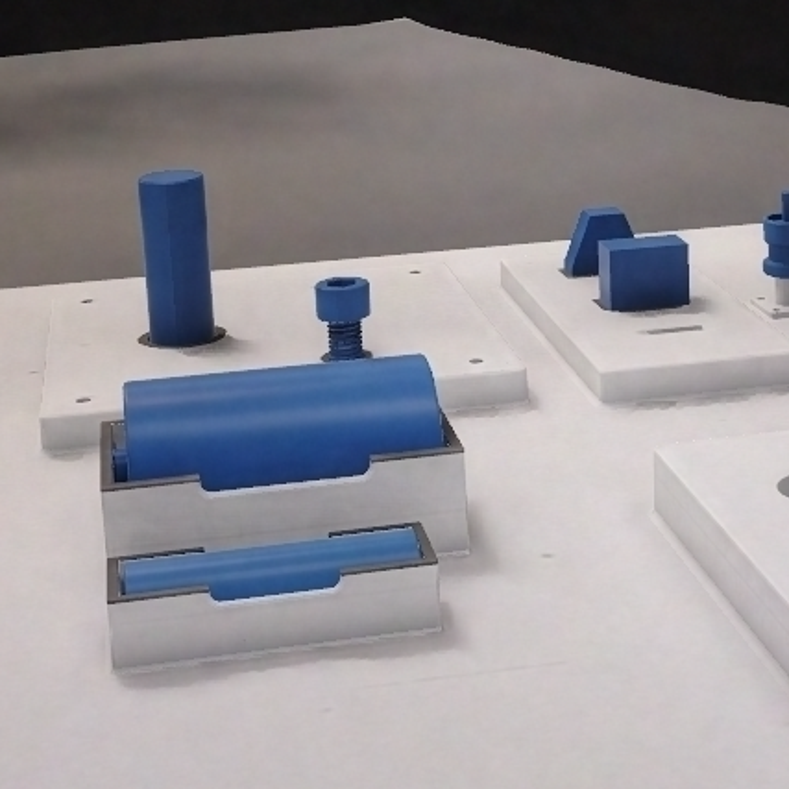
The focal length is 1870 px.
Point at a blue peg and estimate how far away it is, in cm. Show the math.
Position in the image: (161, 200)
Edge pixels: (170, 170), (183, 345)
Span in the image = √((183 − 170)² + (345 − 170)²) = 175 px
Actual span ≈ 4.3 cm
Depth = focal length × actual span / span in the image = 1870 × 4.3 / 175 = 45.9 cm
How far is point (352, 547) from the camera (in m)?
0.317
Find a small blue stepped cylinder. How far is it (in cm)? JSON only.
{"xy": [784, 235], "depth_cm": 49.7}
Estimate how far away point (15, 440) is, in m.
0.423
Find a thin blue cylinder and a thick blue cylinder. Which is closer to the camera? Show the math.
Thin blue cylinder: pixel (296, 575), depth ≈ 31.3 cm
Thick blue cylinder: pixel (374, 418), depth ≈ 34.7 cm
Compare the depths: 31.3 < 34.7
Closer: thin blue cylinder
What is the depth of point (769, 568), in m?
0.304
